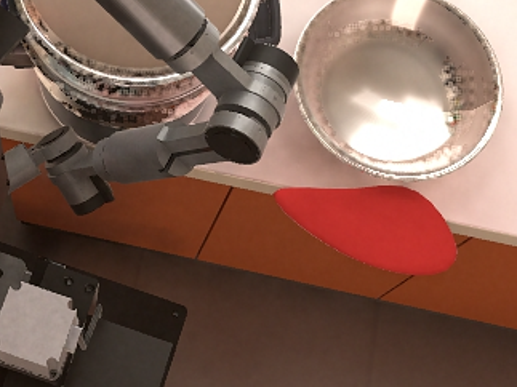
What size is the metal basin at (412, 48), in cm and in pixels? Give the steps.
True size ≈ 29.2 cm
Edges: (321, 6), (473, 158)
Size in the image = sqrt((473 - 321)^2 + (158 - 6)^2) = 215 px
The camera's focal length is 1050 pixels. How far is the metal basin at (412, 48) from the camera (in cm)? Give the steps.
Distance from the camera = focal length * true size / size in the image = 1050 * 29.2 / 215 = 142.6 cm
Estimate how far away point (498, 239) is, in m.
1.490
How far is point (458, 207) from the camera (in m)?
1.474
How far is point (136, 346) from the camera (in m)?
0.930
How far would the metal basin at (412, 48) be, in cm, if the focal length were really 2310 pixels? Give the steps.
Distance from the camera = focal length * true size / size in the image = 2310 * 29.2 / 215 = 313.7 cm
